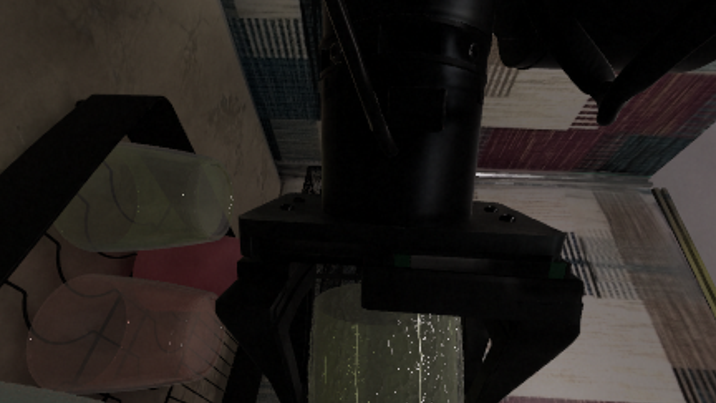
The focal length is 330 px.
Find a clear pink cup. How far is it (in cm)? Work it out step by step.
Pixel: (146, 344)
Endpoints: (125, 276), (125, 391)
Size in pixels = 391 - 276 = 115 px
Physical size ≈ 7.5 cm
Distance from the camera = focal length · physical size / size in pixels = 330 · 7.5 / 115 = 21.5 cm
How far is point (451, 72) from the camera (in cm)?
9.2
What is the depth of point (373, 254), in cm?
10.7
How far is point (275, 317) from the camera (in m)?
0.110
